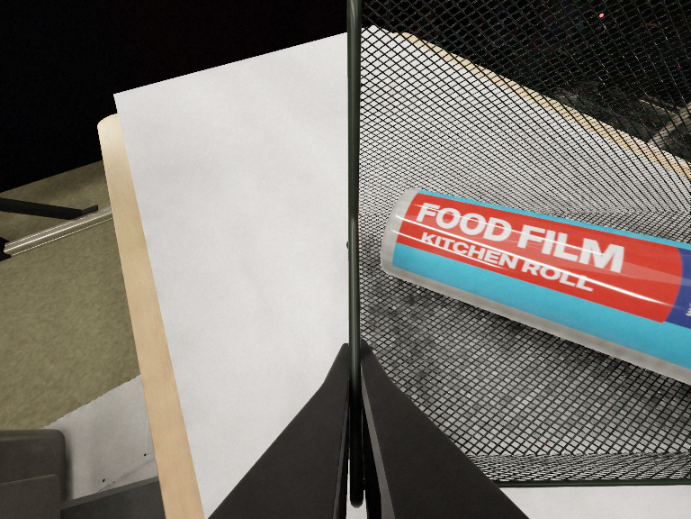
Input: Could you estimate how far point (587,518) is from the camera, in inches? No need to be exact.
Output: 5
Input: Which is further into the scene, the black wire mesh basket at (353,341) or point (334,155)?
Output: point (334,155)
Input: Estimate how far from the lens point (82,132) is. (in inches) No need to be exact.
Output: 40
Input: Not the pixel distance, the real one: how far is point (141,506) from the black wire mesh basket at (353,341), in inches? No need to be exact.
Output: 20
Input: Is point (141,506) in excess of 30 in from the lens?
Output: nope
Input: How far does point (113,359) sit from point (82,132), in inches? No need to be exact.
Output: 36
